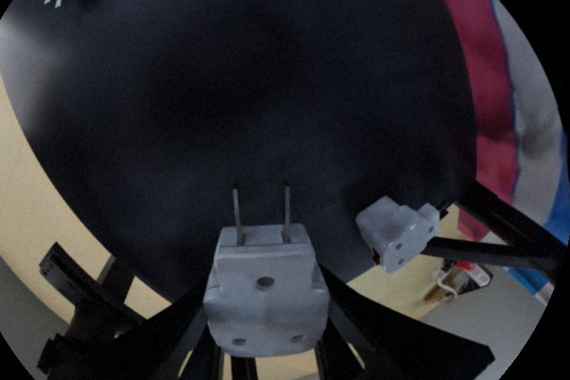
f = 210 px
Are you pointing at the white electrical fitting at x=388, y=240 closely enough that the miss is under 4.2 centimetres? no
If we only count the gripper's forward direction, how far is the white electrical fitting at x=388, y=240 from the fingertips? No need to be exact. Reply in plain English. 3 centimetres or so.
